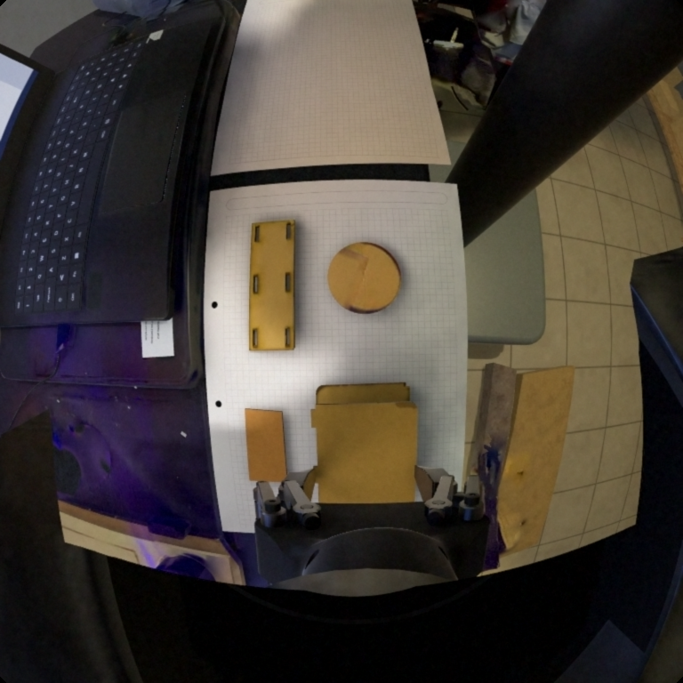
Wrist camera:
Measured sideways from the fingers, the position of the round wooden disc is 0.3 cm right.
